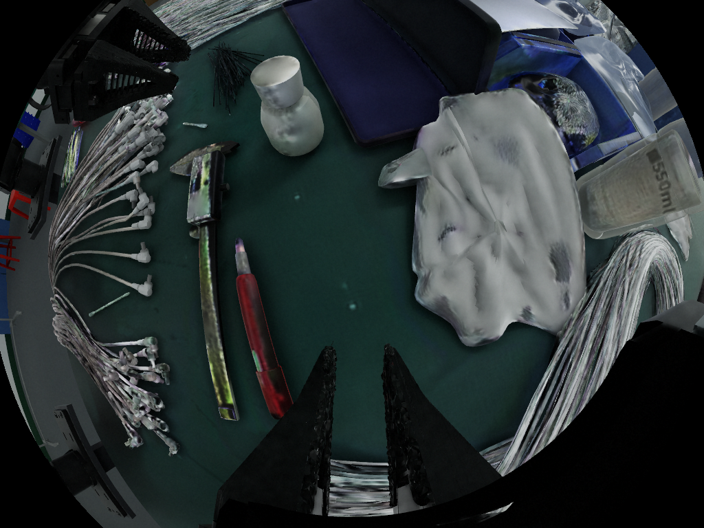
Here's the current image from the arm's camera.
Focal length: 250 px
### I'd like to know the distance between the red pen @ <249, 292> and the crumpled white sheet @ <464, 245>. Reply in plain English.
That's roughly 145 millimeters.

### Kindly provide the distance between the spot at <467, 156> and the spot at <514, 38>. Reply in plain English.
Close to 139 millimeters.

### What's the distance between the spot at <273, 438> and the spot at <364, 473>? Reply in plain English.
My estimate is 138 millimeters.

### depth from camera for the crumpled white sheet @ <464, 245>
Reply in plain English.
Around 148 millimeters.

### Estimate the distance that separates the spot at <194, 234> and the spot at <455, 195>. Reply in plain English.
That's roughly 197 millimeters.

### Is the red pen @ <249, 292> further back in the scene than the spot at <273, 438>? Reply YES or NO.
YES

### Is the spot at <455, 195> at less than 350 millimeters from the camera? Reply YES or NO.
YES

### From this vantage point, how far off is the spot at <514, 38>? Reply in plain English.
The camera is 118 millimeters from the spot at <514, 38>.

